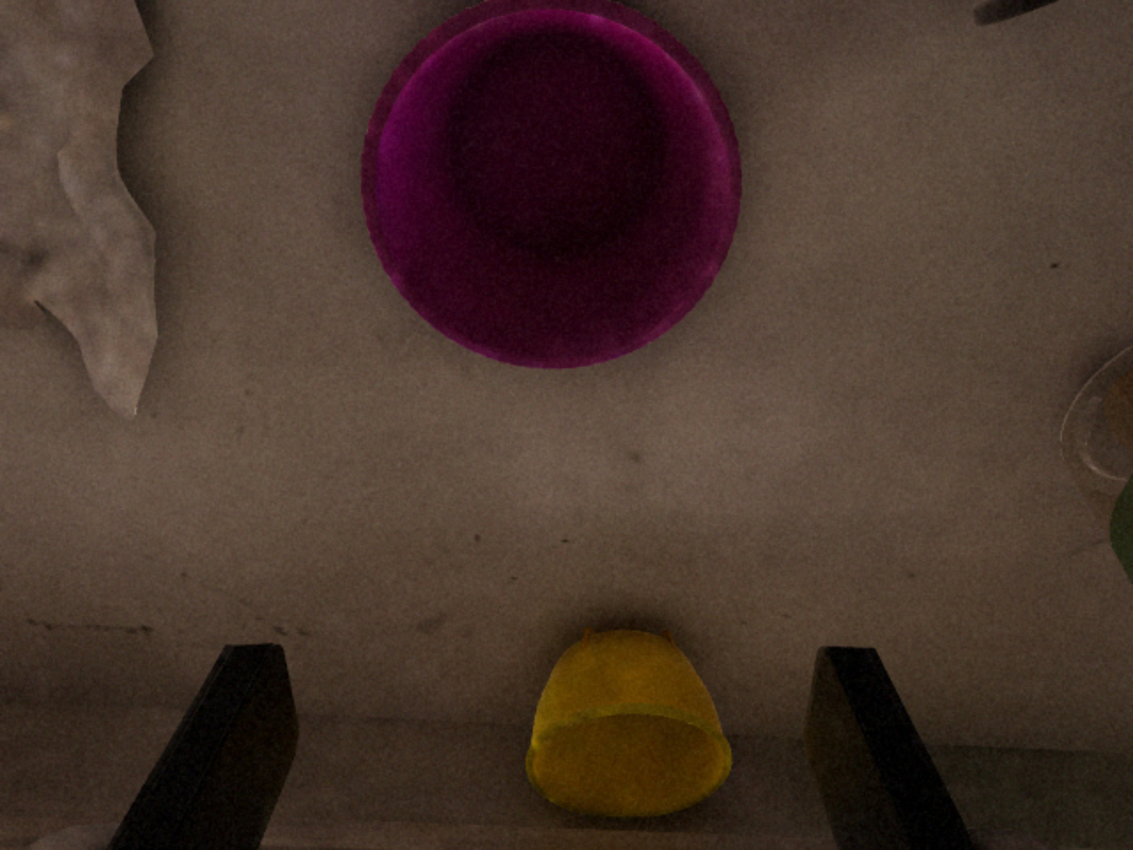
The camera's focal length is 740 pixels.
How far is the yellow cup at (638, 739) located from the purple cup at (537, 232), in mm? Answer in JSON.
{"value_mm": 173}
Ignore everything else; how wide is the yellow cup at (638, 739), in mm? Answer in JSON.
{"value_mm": 52}
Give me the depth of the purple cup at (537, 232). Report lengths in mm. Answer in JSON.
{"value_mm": 152}
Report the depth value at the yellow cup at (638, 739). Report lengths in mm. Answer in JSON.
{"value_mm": 245}
